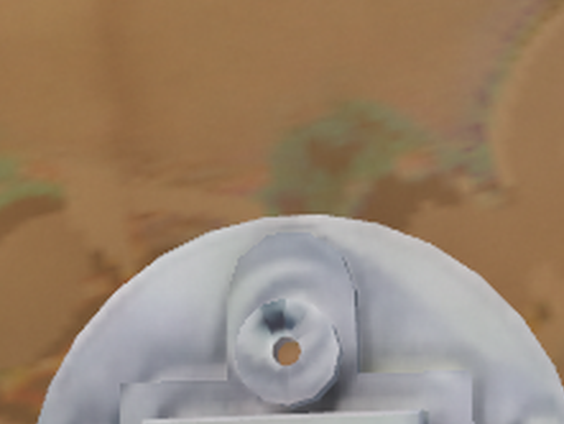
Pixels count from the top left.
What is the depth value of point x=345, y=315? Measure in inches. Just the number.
5.4

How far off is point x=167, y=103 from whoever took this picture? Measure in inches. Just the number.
8.3

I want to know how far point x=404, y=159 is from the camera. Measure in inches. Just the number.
8.1

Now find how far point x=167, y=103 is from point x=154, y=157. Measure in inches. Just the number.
0.3

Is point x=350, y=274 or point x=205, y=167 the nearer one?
point x=350, y=274

